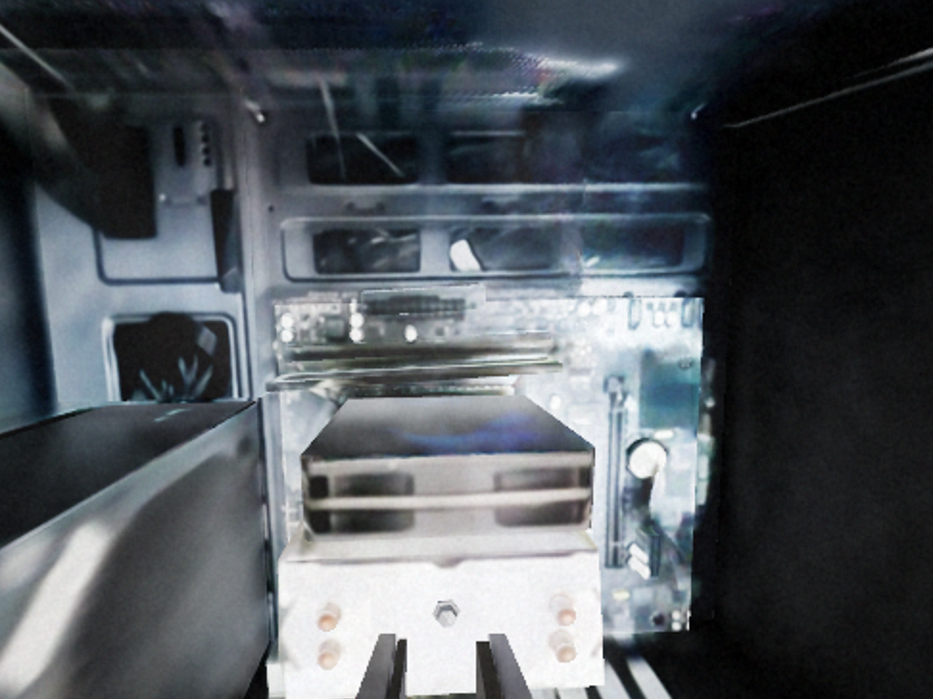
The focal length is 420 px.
Operator: how far to strafe and how far to raise or lower to aim at the spot at pixel (505, 409)
Round it. Reply in plain English.
Robot: 0.03 metres to the right and 0.06 metres up in the gripper's own frame.
Operator: Measured only along the gripper's pointing direction, how far away from the fingertips is the computer motherboard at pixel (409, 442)? Round it. Reply in plain English.
Robot: 0.03 metres more.
Operator: Left or right: which way must the jaws travel to line up with the spot at pixel (162, 377)? Reply in plain English.
Robot: It's left for the spot at pixel (162, 377).
Operator: Quick one: in the hand's frame, is the computer motherboard up or down from the tool line, and how far? Round it. Reply in plain English.
Robot: Estimate: 0.05 metres up.
Operator: In its own camera frame, must the tool tip rise or drop to point straight at the spot at pixel (162, 377)? Reply in plain English.
Robot: Go up.
Operator: How far left or right of the fingertips is the computer motherboard? Round it. Reply in plain English.
Robot: Estimate: 0.01 metres to the left.
Operator: What's the approach-axis offset to the spot at pixel (505, 409) from the fingertips? Round it. Reply in plain English.
Robot: That'd be 0.07 metres.
